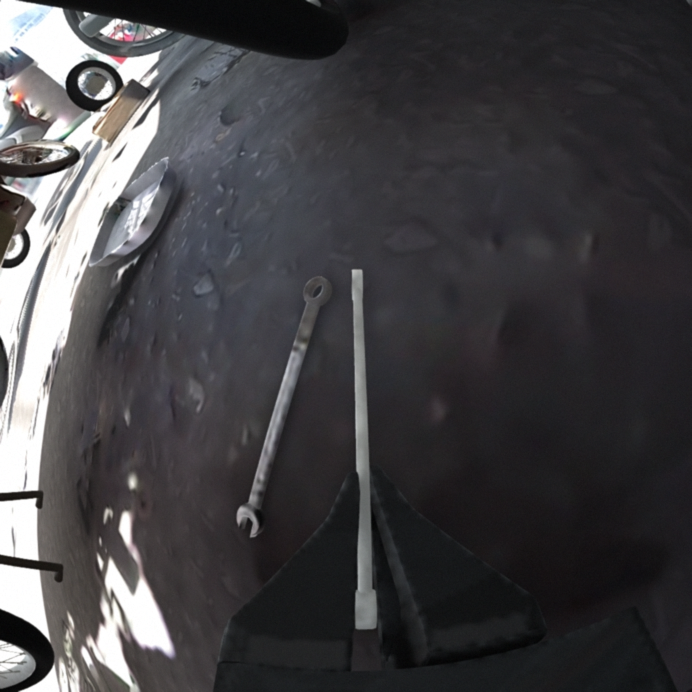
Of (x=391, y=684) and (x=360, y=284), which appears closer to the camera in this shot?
(x=391, y=684)

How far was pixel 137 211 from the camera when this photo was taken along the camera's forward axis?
428 mm

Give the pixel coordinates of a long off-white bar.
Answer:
(368, 601)

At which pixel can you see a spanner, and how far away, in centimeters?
(253, 511), 18.1 centimeters

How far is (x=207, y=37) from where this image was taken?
152 mm

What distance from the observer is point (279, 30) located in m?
0.166

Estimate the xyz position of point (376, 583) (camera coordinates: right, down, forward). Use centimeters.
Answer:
(0.9, 7.0, 8.7)

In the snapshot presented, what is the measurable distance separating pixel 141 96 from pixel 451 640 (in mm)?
1459

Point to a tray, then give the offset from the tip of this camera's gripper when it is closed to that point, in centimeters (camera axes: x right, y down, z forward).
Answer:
(124, 236), offset (-33.0, -20.6, 31.3)

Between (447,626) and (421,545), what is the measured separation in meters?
0.023

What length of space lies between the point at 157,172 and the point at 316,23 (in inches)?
13.09

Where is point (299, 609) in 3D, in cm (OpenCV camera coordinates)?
(-0.7, 4.2, 4.5)

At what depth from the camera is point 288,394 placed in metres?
0.189

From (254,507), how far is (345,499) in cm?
11.7

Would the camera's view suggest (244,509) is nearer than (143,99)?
Yes

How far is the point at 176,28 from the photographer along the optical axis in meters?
0.133

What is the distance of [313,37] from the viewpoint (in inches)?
7.61

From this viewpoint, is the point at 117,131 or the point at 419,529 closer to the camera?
the point at 419,529

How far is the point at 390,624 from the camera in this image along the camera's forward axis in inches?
2.94

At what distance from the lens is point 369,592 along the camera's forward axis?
0.084 meters
